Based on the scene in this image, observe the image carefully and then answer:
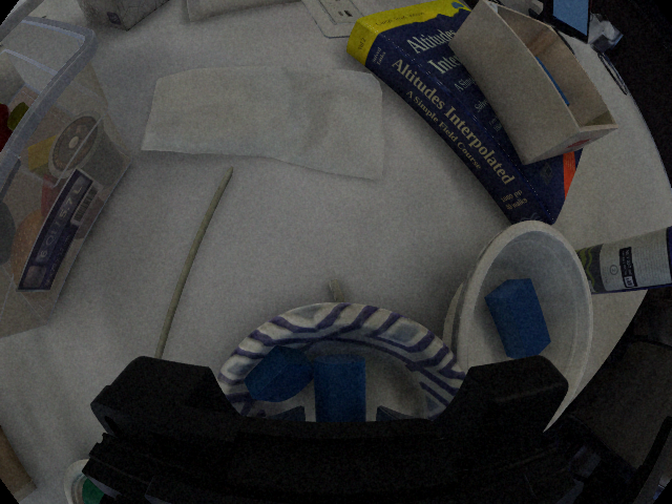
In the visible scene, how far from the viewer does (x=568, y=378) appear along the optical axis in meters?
0.152

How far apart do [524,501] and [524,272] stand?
0.224 metres

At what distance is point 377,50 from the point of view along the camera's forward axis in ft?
0.634

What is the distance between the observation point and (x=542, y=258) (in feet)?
0.588

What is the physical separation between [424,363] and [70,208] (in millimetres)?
230

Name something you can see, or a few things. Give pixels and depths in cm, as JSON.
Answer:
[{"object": "blue block", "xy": [347, 380], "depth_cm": 13.3}, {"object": "wooden box", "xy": [503, 81], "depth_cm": 16.2}, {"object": "white paper towel", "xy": [281, 122], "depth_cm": 18.1}, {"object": "thick blue book", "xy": [404, 67], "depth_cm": 19.0}]

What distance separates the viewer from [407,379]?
0.155m

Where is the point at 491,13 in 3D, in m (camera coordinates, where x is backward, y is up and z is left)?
(-0.134, 0.184, -0.120)

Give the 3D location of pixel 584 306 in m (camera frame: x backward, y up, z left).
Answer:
(-0.162, -0.044, -0.203)

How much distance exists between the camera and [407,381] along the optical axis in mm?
155

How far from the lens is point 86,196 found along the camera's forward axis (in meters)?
0.129

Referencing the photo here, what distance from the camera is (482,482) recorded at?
27mm

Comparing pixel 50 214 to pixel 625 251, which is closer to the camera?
pixel 50 214

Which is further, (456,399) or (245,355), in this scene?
(245,355)

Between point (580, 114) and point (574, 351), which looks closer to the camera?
point (574, 351)

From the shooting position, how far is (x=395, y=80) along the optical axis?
0.679 ft

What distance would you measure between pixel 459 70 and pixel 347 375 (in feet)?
0.810

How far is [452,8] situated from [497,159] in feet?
0.675
